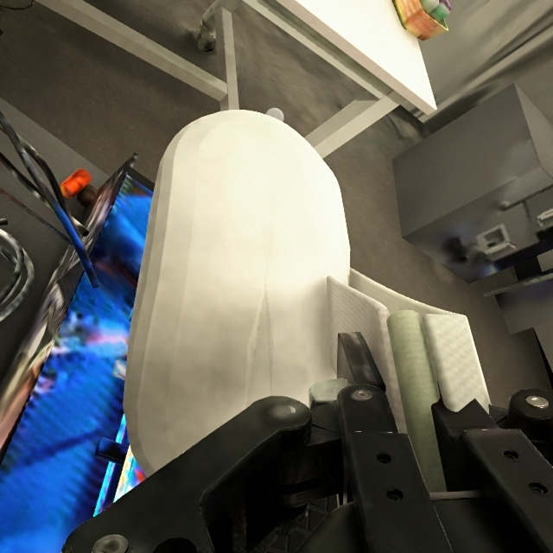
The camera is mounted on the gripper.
Does the basket near [420, 21] fall at a range of less than 200 cm from the camera? Write 1 for yes and 0 for no.

1

How long would a straight line from the spot at [117, 133] to the basket near [420, 21] be? Reply in plain English.

89.0 cm or so.

Say which is nearer to the lens: the spot at [378, 81] or the spot at [179, 372]. Reply in plain English.

Closer: the spot at [179, 372]

Find the real distance, not the image one, between the spot at [179, 86] and the spot at [315, 38]. Reply in plain English.

approx 96.2 cm

Which has the lower depth value, the spot at [543, 523] or the spot at [179, 86]? Reply in plain English.

The spot at [543, 523], I think.

